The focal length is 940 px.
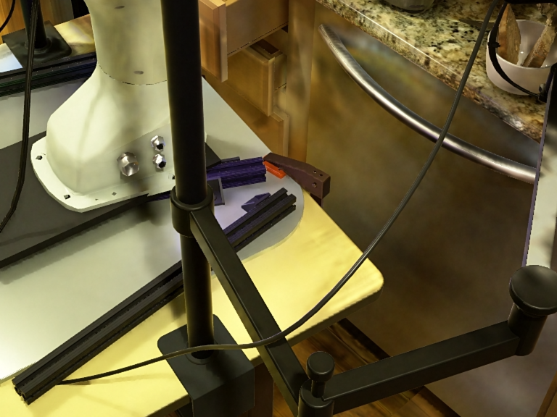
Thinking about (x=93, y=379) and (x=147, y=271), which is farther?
(x=147, y=271)

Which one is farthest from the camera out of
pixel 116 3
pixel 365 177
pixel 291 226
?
pixel 365 177

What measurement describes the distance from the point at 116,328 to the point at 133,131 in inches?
9.36

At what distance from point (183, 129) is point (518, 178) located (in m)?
0.700

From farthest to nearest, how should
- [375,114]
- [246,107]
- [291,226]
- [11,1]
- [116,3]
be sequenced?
[11,1] → [246,107] → [375,114] → [291,226] → [116,3]

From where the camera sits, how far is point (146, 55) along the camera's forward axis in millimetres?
1047

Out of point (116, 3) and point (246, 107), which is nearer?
point (116, 3)

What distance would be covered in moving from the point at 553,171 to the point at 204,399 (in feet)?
1.462

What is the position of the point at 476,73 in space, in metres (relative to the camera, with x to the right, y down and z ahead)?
(0.278, -0.190, 1.313)

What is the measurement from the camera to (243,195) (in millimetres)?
1189

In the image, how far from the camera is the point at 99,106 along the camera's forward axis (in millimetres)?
1106

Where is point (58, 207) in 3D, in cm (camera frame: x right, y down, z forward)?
(-26.6, -0.1, 113.1)

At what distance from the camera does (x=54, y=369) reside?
3.226 ft

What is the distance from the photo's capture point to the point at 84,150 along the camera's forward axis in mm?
1104

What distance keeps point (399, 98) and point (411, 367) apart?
845 mm

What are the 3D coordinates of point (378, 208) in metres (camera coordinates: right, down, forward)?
(0.181, 0.001, 1.688)

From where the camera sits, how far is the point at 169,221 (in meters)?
1.157

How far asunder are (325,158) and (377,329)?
40.0 centimetres

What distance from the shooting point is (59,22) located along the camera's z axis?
1964 mm

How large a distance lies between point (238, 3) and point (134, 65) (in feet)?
1.695

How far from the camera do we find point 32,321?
1052mm

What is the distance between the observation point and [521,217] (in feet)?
4.621
